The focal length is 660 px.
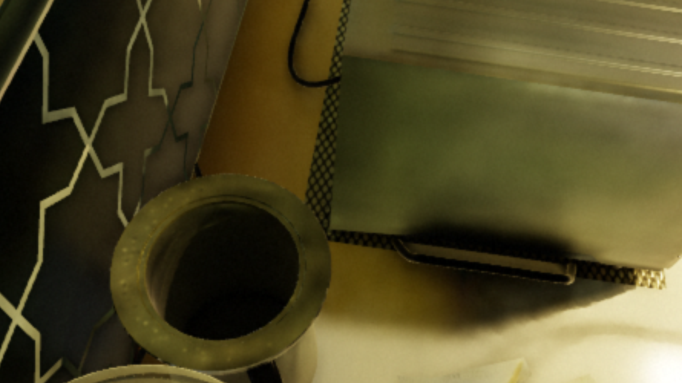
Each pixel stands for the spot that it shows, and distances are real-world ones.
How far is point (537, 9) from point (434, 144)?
11.1cm

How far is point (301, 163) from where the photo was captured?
656 millimetres

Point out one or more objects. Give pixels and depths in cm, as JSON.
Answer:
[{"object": "metal pitcher", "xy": [190, 301], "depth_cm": 53.3}]

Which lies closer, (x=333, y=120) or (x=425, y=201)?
(x=425, y=201)

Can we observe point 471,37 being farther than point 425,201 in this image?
No

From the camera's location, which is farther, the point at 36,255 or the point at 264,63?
the point at 264,63

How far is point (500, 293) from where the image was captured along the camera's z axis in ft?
1.947

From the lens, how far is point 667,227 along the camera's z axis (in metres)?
0.516

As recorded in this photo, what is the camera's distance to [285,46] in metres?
0.735

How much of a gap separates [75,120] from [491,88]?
24.4 centimetres

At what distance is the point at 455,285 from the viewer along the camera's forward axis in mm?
595

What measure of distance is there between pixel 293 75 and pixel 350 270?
0.725 feet

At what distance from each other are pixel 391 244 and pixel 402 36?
0.828 ft

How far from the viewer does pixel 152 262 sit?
1.360 feet

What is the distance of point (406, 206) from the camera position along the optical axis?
0.540 meters

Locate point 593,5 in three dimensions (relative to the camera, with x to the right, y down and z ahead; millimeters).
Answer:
(165, -122, 430)

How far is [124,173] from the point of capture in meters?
0.462

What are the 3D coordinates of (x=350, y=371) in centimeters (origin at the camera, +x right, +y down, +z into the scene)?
(0.8, 15.1, 55.0)
